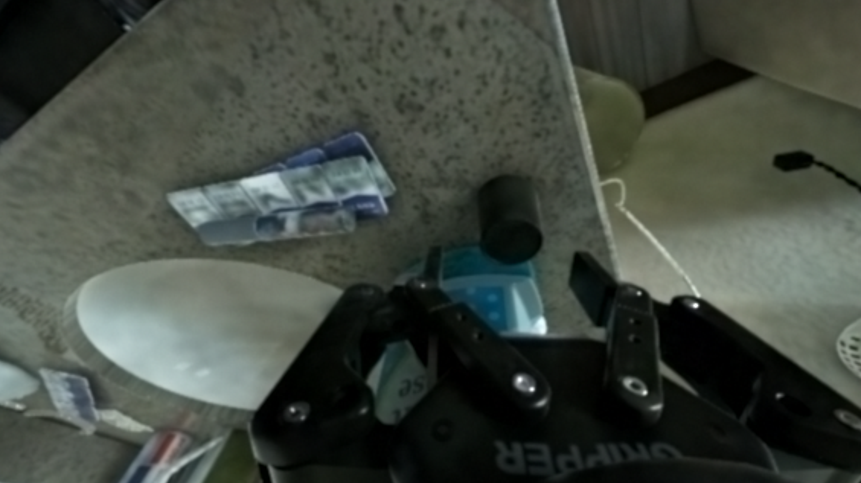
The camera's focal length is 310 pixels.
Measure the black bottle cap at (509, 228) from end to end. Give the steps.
True size ≈ 6.1 cm
Edge pixels: (504, 173), (513, 265)
Size in the image = √((513 - 504)² + (265 - 173)²) = 92 px
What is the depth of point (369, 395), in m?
0.069
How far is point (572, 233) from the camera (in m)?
0.238
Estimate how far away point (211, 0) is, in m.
0.149
